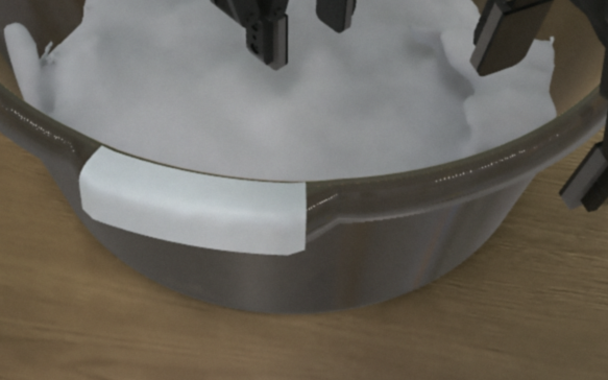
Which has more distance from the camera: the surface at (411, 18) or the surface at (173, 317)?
surface at (411, 18)
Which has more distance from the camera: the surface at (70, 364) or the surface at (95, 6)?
surface at (95, 6)
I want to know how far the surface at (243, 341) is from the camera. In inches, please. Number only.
20.2
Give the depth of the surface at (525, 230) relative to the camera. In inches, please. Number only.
22.2
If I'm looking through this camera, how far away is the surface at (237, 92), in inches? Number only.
22.5
